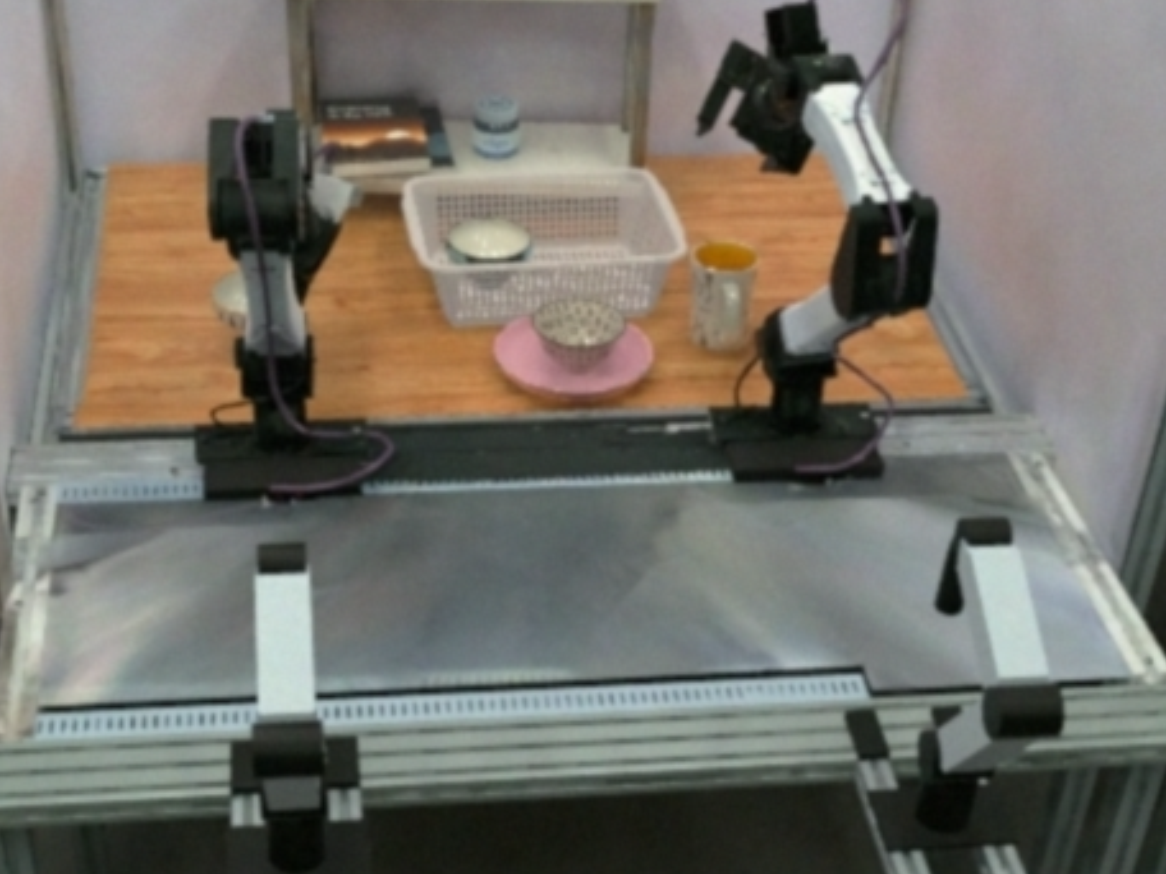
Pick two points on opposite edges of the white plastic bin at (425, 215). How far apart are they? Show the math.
True size ≈ 34.7 cm
Edges: (417, 252), (684, 238)
Size in the image = sqrt((684 - 417)^2 + (252 - 238)^2) = 267 px
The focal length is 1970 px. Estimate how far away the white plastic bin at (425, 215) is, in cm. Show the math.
Distance from the camera = focal length * true size / size in the image = 1970 * 34.7 / 267 = 256.0 cm
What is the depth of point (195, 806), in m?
1.87
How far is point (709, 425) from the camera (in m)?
2.40
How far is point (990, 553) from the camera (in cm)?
170.1
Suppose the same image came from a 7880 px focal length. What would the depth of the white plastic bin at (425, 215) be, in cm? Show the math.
Distance from the camera = focal length * true size / size in the image = 7880 * 34.7 / 267 = 1024.1 cm
